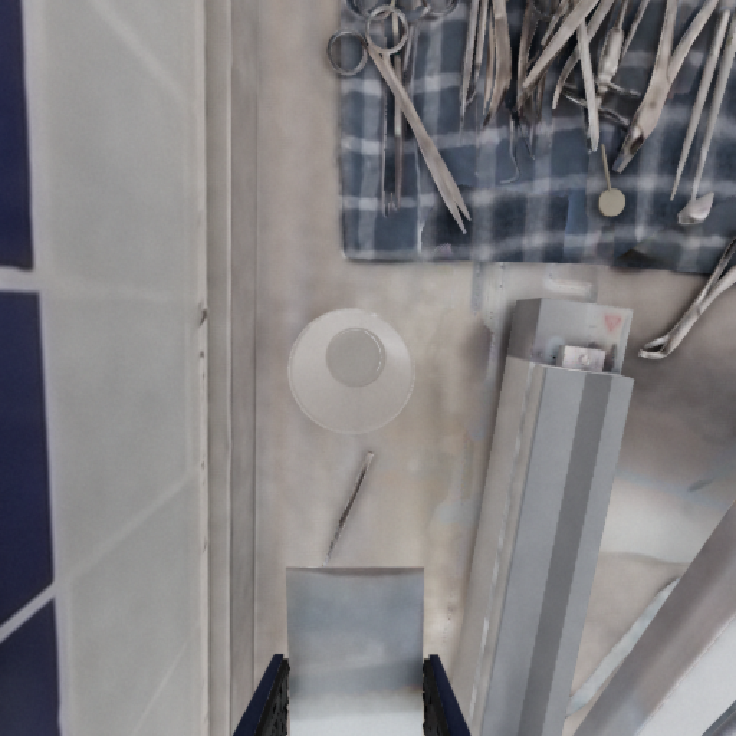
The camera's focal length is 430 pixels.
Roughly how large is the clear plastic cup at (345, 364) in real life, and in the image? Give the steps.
Actual size ≈ 7.1 cm
Opposite edges: (307, 326), (396, 416)
Apparent size = √((396 − 307)² + (416 − 326)²) = 127 px
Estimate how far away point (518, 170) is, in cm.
30.4
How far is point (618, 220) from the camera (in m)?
0.310
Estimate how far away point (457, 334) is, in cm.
32.3
